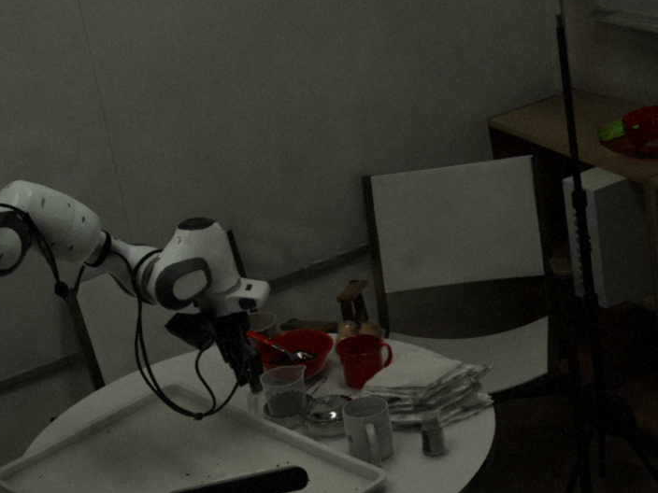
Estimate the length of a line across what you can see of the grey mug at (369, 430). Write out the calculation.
Real span ≈ 8.1 cm
Edge pixels: (345, 435), (391, 427)
Apparent span = √((391 - 345)² + (435 - 427)²) = 47 px
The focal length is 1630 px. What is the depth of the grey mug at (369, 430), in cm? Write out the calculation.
Distance from the camera = focal length · real span / apparent span = 1630 · 8.1 / 47 = 280.9 cm
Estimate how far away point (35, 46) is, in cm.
370.4
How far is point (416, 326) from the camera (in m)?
4.365
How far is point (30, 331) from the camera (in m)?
3.879
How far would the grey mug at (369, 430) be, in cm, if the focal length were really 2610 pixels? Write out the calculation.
Distance from the camera = focal length · real span / apparent span = 2610 · 8.1 / 47 = 449.8 cm
